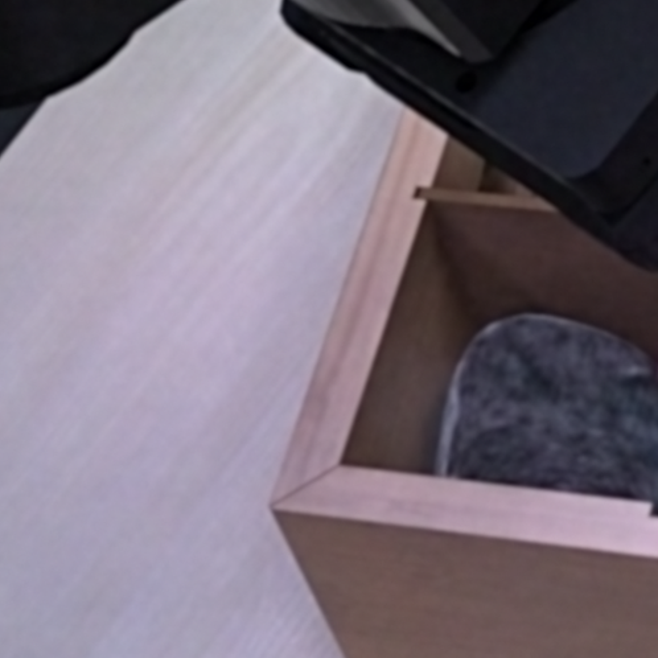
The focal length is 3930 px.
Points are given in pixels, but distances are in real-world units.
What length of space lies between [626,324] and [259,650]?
108 millimetres

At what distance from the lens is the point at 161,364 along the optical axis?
2.996 ft

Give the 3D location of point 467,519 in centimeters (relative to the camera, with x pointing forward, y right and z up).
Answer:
(77.8, 2.7, -3.8)

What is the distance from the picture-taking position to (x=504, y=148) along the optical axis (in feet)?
2.103

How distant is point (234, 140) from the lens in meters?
0.946

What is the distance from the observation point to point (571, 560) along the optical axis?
0.773 meters

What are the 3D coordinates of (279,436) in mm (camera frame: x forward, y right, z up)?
(893, -11, -24)

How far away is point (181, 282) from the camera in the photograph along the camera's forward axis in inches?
36.43

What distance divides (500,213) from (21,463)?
0.147 m

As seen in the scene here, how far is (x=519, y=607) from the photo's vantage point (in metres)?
0.796

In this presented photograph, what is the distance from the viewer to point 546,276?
0.838 meters

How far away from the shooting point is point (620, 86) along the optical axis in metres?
0.609

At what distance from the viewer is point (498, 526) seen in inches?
30.51

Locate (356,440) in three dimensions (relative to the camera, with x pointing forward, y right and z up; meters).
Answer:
(0.801, 0.006, -0.023)
